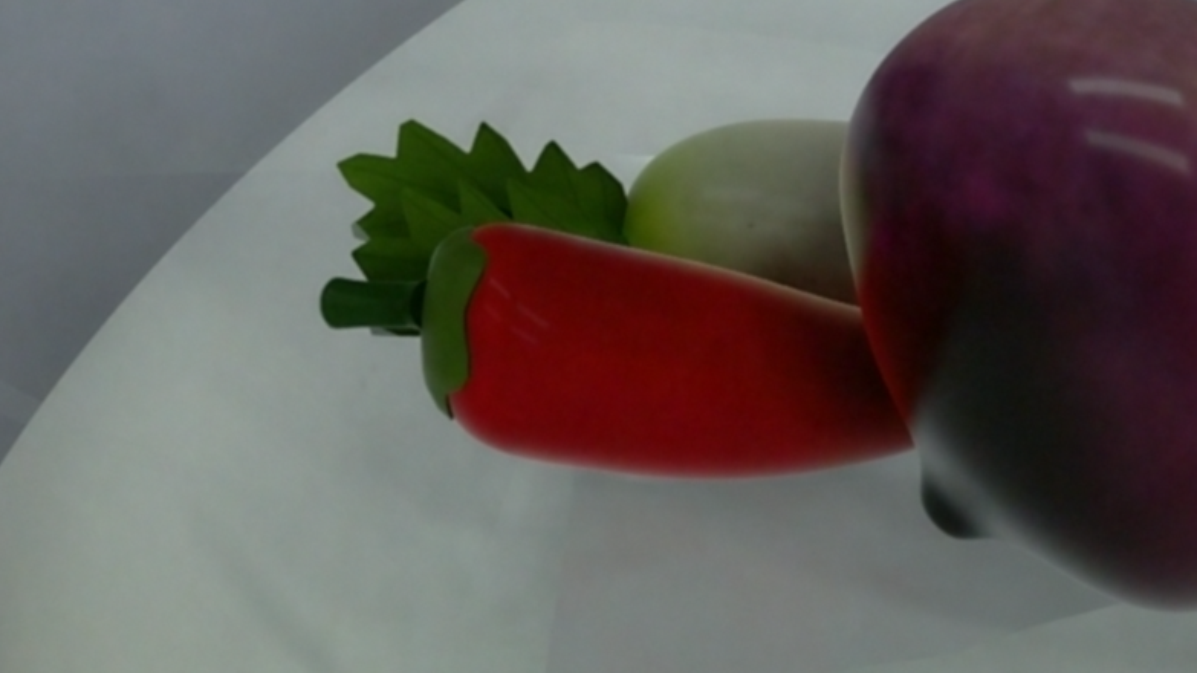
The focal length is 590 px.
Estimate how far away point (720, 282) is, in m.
0.075
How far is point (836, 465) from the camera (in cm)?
8.1
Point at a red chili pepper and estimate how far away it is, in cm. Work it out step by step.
Pixel: (774, 386)
Edges: (595, 470), (643, 251)
Size in pixels = sqrt((643 - 595)**2 + (470 - 251)**2) = 224 px
Real size ~ 2.8 cm
Depth = focal length * real size / size in pixels = 590 * 2.8 / 224 = 7.4 cm
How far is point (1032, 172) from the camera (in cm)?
3.2
